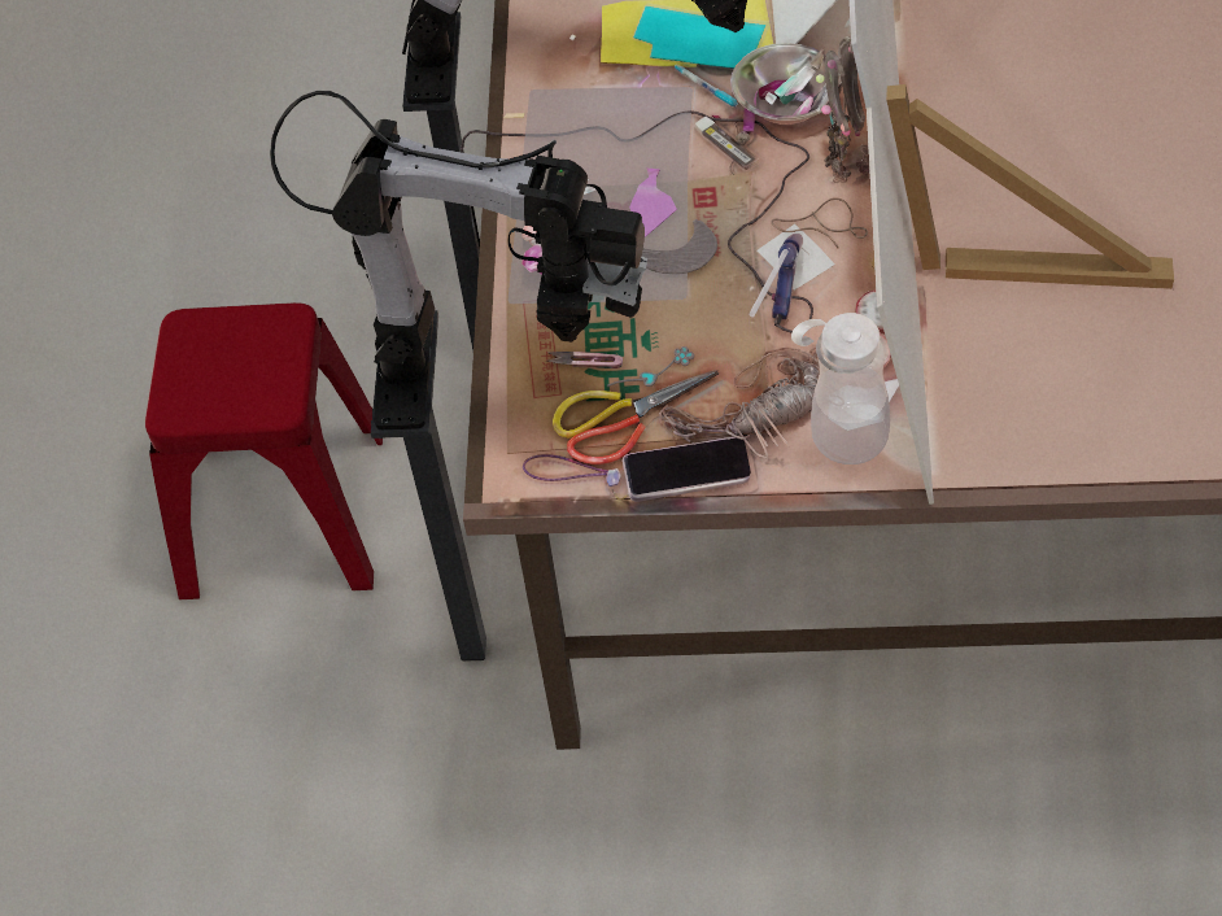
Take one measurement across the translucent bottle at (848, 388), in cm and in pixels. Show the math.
Real size ≈ 9.7 cm
Edges: (813, 396), (884, 381)
Size in the image = sqrt((884 - 813)^2 + (396 - 381)^2) = 73 px
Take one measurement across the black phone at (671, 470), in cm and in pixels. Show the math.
Real size ≈ 16.7 cm
Edges: (625, 479), (748, 457)
Size in the image = sqrt((748 - 625)^2 + (479 - 457)^2) = 125 px
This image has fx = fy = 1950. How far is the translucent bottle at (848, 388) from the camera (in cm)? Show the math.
Distance from the camera = focal length * real size / size in the image = 1950 * 9.7 / 73 = 259.1 cm
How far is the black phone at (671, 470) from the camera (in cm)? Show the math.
Distance from the camera = focal length * real size / size in the image = 1950 * 16.7 / 125 = 260.5 cm
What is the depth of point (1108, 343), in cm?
271.7
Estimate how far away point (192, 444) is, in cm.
315.1
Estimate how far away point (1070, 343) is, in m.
2.72
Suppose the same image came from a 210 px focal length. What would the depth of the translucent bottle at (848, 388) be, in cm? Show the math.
Distance from the camera = focal length * real size / size in the image = 210 * 9.7 / 73 = 27.9 cm
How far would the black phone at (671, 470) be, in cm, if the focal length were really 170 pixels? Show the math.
Distance from the camera = focal length * real size / size in the image = 170 * 16.7 / 125 = 22.7 cm
